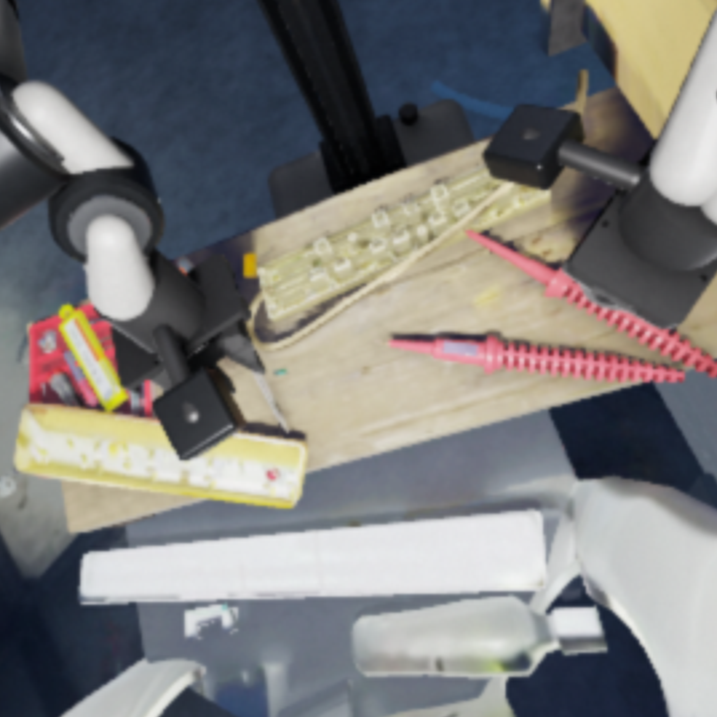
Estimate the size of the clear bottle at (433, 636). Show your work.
Actual span ≈ 15.8 cm
Edges: (350, 636), (556, 636)
Span in pixels = 556 − 350 = 206 px
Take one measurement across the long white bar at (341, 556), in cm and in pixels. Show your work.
Actual span ≈ 43.2 cm
Edges: (83, 564), (545, 550)
Span in pixels = √((545 − 83)² + (564 − 550)²) = 462 px
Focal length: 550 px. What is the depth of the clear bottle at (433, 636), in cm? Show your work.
Depth = focal length × actual span ÷ span in pixels = 550 × 15.8 ÷ 206 = 42.2 cm
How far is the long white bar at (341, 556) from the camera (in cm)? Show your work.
Depth = focal length × actual span ÷ span in pixels = 550 × 43.2 ÷ 462 = 51.4 cm
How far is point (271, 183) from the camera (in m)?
1.273
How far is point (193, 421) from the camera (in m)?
0.321
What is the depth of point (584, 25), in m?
0.507
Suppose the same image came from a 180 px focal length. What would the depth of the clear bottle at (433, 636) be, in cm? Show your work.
Depth = focal length × actual span ÷ span in pixels = 180 × 15.8 ÷ 206 = 13.8 cm
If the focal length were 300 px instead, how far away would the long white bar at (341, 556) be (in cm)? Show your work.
Depth = focal length × actual span ÷ span in pixels = 300 × 43.2 ÷ 462 = 28.1 cm
